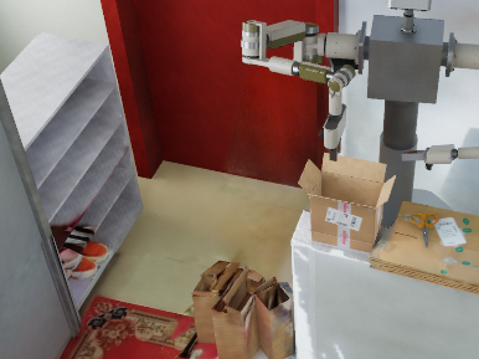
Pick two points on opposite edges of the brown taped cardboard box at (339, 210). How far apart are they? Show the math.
True size: about 35.6 cm
Endpoints: (332, 248), (351, 157)
Size in the image = sqrt((351 - 332)^2 + (248 - 157)^2) = 93 px
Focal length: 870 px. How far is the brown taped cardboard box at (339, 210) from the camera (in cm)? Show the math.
Depth = focal length * true size / size in the image = 870 * 35.6 / 93 = 333.0 cm
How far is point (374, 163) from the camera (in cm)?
318.4
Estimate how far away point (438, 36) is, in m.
3.186
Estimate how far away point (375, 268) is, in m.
3.240
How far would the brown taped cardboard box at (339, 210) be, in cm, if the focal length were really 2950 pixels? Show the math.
Depth = focal length * true size / size in the image = 2950 * 35.6 / 93 = 1129.2 cm
